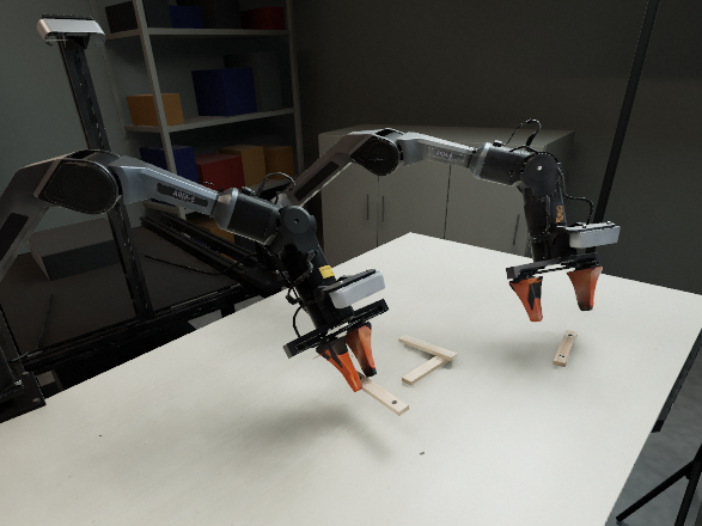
Query: Which sits further from the lens, the spot at x=388, y=190 or the spot at x=389, y=150?
Result: The spot at x=388, y=190
Query: Does the gap between the lens and the spot at x=602, y=216 exceed 3 m? Yes or no?
Result: No
Query: depth from camera for the spot at x=183, y=264
Use meters.
Result: Roughly 1.23 m
Query: depth of the spot at x=266, y=213
Use meters.
Result: Roughly 0.61 m
